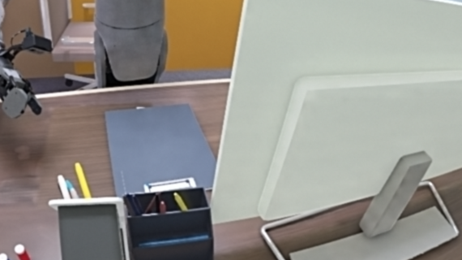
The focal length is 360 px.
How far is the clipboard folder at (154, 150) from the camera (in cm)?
87.4
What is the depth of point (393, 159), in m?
0.572
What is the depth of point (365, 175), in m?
0.570
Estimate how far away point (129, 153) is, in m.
0.803
